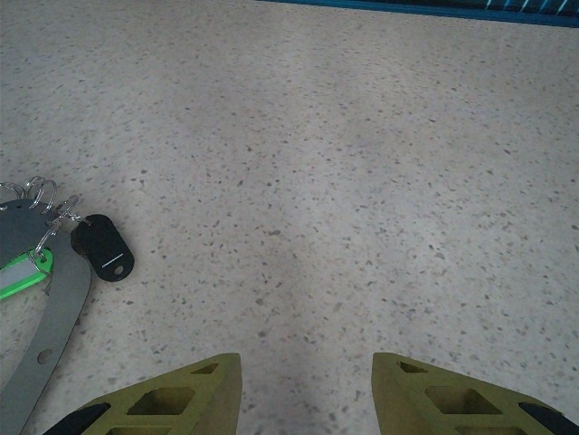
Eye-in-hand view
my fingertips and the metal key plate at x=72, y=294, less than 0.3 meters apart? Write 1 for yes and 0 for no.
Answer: 1
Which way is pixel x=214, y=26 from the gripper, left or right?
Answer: left
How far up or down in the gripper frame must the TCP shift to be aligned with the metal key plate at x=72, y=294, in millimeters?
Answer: Move the gripper 27 millimeters down.
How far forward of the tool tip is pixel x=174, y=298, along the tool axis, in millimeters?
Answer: 80 millimeters from the fingertips.
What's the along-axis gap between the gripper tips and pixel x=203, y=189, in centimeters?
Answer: 13.9 centimeters forward.
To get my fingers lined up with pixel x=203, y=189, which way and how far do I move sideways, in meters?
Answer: It comes to 0.068 meters left.
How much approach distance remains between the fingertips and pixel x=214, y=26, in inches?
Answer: About 11.7 inches along the axis.
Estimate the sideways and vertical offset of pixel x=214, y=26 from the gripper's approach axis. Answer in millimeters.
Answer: To center pixel x=214, y=26 on the tool axis, the gripper moves 89 millimeters left and 151 millimeters up.
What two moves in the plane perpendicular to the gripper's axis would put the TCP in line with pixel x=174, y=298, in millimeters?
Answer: It's 72 millimeters left and 31 millimeters down in the gripper's frame.
